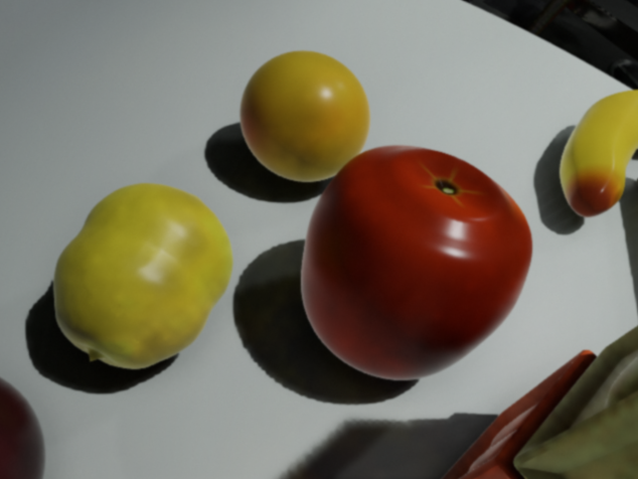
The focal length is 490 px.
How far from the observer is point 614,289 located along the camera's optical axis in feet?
0.80

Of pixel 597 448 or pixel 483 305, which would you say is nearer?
pixel 597 448

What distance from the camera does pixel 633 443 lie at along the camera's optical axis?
0.295 feet

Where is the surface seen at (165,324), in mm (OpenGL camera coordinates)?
(-43, -24, -136)

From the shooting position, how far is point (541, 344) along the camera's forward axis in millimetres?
209

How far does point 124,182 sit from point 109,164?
0.01 m

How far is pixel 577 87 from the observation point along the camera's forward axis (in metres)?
0.39

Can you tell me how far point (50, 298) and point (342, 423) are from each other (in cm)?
11.1

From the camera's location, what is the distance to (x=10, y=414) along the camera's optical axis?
109 millimetres

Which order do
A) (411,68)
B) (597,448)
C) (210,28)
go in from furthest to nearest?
(411,68)
(210,28)
(597,448)

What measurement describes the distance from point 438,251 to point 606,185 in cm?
16.4

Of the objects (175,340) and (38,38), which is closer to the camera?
(175,340)

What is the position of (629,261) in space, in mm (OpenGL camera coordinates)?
(165, -12, -260)

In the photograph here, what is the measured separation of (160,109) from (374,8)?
0.730 ft

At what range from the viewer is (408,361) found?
14.9 centimetres

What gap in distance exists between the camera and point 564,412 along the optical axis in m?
0.12

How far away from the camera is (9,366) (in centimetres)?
15.3
